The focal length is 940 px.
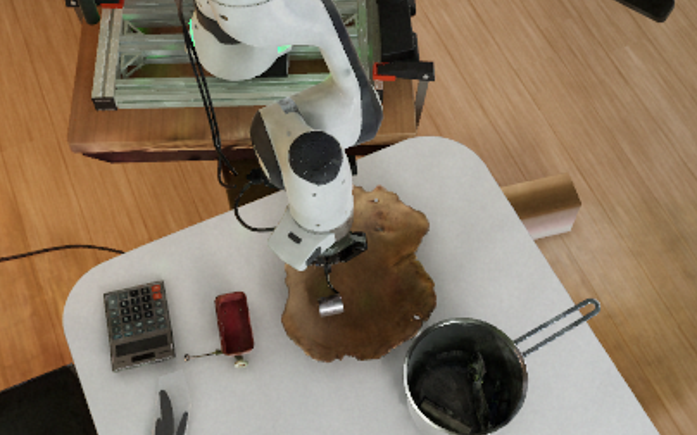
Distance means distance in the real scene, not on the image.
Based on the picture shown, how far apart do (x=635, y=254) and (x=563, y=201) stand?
25.5 centimetres

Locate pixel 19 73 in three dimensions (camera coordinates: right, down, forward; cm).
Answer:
(-92.9, -40.7, 264.1)

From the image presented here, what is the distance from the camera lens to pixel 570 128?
253.0cm

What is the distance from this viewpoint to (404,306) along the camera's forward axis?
146.2 cm

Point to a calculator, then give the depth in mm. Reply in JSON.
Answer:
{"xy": [149, 339], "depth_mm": 1462}

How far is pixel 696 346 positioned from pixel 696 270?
19.9 cm

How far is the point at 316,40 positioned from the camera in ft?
3.730

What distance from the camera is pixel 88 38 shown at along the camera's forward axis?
1740 mm

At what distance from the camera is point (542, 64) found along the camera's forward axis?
2.630m

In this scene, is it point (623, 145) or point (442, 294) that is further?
point (623, 145)

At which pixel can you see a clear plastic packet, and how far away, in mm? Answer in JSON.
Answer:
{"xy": [173, 413], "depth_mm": 1412}

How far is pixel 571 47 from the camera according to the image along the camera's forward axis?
2657 millimetres

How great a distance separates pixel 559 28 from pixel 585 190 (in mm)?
530

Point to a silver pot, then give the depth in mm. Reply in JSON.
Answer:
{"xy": [442, 358], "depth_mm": 1453}

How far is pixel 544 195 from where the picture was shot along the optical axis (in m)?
2.266

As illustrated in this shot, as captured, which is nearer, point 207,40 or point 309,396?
point 309,396

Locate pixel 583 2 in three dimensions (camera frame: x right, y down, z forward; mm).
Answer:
(677, -618, 2733)

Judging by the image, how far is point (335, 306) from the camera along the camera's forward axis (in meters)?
1.451

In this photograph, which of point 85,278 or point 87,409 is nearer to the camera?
point 85,278

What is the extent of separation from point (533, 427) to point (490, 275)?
0.251 meters
